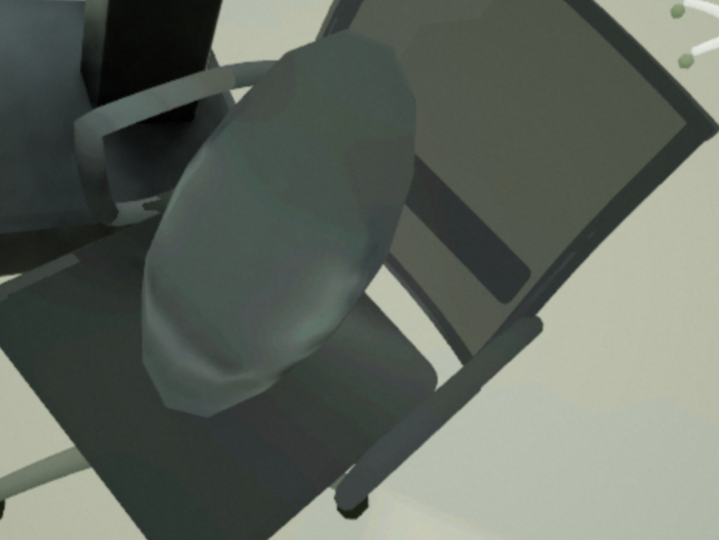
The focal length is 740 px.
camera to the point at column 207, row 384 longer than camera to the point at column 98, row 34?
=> No.
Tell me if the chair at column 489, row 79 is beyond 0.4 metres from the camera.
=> Yes.
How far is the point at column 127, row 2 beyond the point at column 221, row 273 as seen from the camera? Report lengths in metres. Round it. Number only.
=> 0.46
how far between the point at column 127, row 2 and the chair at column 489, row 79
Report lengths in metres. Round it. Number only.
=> 0.61
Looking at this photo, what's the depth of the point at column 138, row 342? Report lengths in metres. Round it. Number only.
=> 0.90
